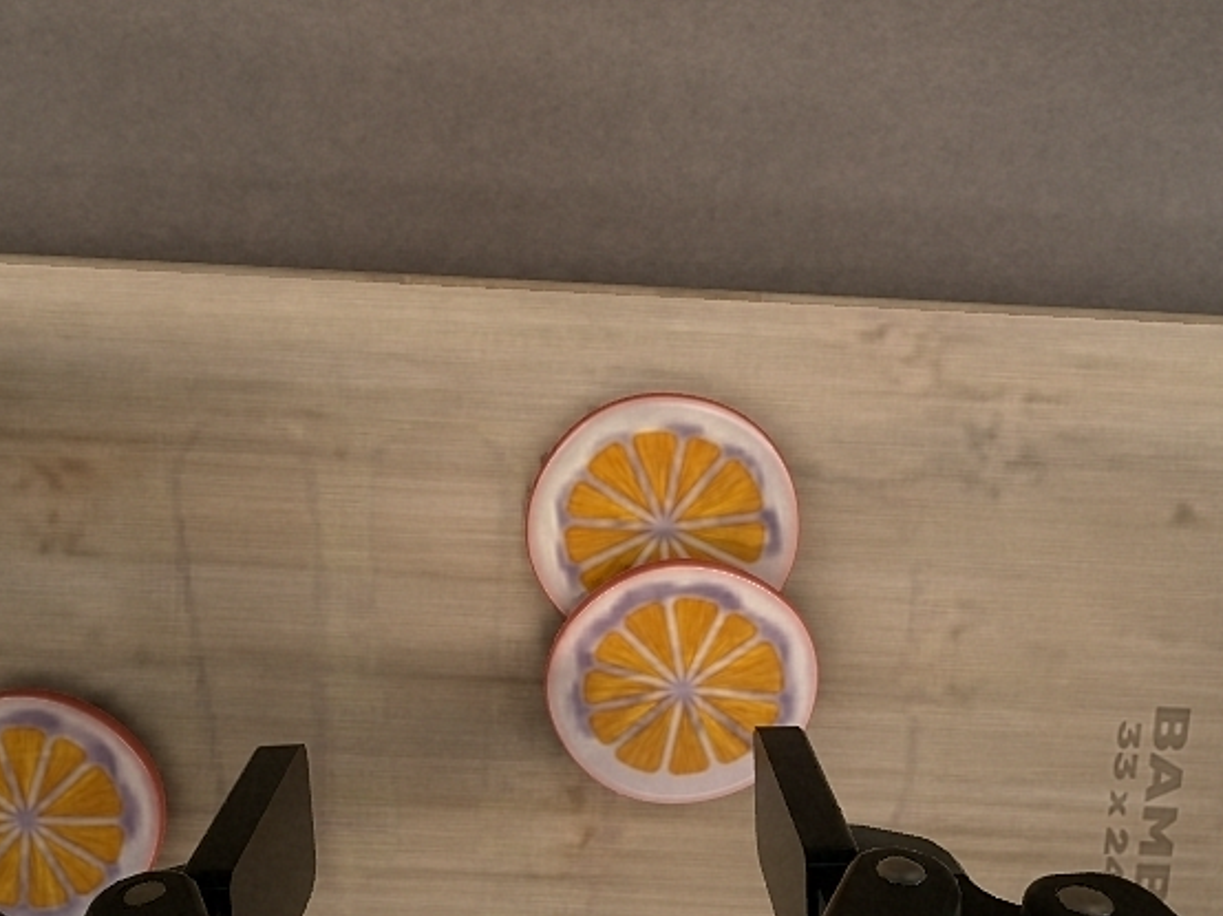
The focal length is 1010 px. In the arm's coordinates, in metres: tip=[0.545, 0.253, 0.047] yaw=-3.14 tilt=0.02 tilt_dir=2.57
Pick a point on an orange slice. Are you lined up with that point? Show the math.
Orange slice: pixel (676, 638)
Where the gripper would land: (543, 662)
Offset right in the image: about 0.027 m
Offset up in the image: about 0.007 m
Image right, in the arm's axes = (cos(yaw), sin(yaw)) = (cos(-3.14), sin(-3.14)) = (-1.000, -0.002)
Image up, in the arm's axes = (-sin(yaw), cos(yaw)) = (0.002, -1.000)
Move = offset right * image right + offset up * image up = 0.027 * (-1.000, -0.002) + 0.007 * (0.002, -1.000) = (-0.027, -0.007) m
Target = tip + move = (0.545, 0.253) + (-0.027, -0.007) = (0.518, 0.246) m
Distance to move = sqrt((-0.027)^2 + (-0.007)^2) = 0.028 m
Lined up (within 0.02 m)? 0.028 >= 0.02, so no
